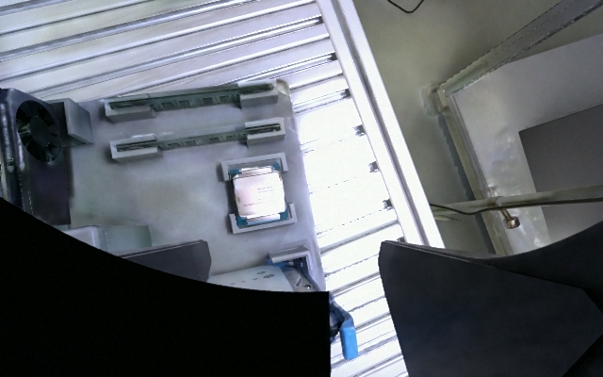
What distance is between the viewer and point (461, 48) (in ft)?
3.81

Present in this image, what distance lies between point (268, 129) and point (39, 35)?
0.22 metres

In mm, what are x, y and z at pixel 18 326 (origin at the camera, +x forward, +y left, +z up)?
(19, 15, -8)

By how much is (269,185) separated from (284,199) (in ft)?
0.06

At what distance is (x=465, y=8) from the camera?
1180mm

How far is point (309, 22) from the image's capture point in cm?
36.8

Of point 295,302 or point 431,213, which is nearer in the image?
point 295,302

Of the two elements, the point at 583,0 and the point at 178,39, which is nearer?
the point at 178,39

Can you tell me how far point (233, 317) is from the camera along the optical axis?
19 mm

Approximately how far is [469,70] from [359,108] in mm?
704

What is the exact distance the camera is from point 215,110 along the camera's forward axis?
32.7cm

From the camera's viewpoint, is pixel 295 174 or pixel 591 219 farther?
pixel 591 219

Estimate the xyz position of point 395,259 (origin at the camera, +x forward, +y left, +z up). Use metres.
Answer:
(0.109, -0.029, -0.022)

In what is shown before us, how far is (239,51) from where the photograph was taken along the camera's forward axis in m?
0.34

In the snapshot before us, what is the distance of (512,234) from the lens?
1.02 m

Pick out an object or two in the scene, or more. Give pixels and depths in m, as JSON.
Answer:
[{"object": "silver cpu", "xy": [267, 191], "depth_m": 0.311}, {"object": "ram stick", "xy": [195, 101], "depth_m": 0.308}]

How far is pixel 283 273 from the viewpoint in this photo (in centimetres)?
27.4

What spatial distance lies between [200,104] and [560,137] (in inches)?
38.88
